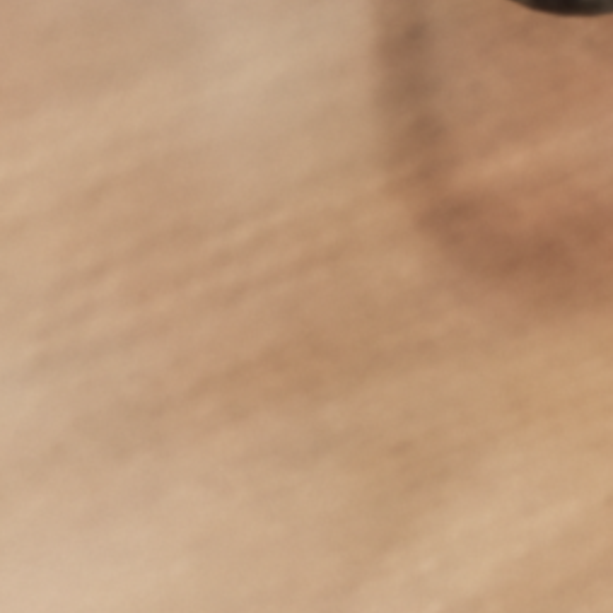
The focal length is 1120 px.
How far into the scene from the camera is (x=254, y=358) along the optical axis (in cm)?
15.7

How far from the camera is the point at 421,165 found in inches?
6.41

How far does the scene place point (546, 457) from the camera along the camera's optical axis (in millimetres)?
158

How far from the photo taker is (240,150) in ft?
0.528

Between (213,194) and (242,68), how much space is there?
0.75 inches

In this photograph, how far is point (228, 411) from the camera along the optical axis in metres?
0.155

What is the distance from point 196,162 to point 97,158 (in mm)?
14

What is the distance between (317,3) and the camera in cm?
16.5

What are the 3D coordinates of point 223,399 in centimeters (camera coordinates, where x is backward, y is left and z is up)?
(-15.6, 1.2, -1.3)

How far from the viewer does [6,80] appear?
0.159 metres

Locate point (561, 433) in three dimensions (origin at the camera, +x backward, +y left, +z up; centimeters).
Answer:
(-15.9, -3.5, -1.8)

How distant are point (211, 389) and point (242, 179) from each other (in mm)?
30

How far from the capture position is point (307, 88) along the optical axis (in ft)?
0.535

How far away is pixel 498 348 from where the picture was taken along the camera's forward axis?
0.160 metres

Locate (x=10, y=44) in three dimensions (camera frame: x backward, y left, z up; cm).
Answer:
(-16.0, 4.3, 3.8)
